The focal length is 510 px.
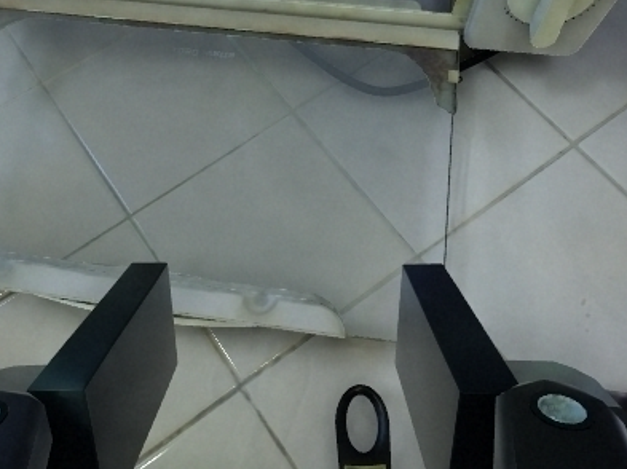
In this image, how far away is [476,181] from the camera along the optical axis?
28.2 centimetres

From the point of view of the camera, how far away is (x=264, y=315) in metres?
0.22

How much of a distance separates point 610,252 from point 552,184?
4.6cm

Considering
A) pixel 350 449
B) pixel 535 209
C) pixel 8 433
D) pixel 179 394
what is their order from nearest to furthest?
1. pixel 8 433
2. pixel 350 449
3. pixel 179 394
4. pixel 535 209

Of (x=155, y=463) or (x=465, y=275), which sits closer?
(x=155, y=463)

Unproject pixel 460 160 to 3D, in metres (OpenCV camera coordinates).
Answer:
(0.081, -0.041, 0.287)

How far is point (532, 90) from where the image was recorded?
30.2 centimetres

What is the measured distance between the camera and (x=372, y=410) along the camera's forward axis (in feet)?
0.79

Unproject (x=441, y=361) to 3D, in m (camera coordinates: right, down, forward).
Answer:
(0.016, 0.016, 0.066)

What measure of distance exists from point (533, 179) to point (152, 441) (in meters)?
0.24

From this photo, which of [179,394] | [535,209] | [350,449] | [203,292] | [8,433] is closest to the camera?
[8,433]

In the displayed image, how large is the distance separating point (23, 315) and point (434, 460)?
0.838ft

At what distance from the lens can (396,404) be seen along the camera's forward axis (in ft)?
0.79

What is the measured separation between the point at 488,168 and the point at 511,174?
0.01 meters

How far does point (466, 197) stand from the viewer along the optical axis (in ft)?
0.91

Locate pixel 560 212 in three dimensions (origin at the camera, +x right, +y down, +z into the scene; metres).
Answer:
(0.131, -0.011, 0.274)

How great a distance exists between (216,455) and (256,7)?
23.7 cm

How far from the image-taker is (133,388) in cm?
7.2

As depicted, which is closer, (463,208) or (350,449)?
(350,449)

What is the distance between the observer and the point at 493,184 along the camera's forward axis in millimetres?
281

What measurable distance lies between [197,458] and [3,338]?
11.8 cm

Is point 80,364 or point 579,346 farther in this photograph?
point 579,346

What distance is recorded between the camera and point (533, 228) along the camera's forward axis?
0.27 meters
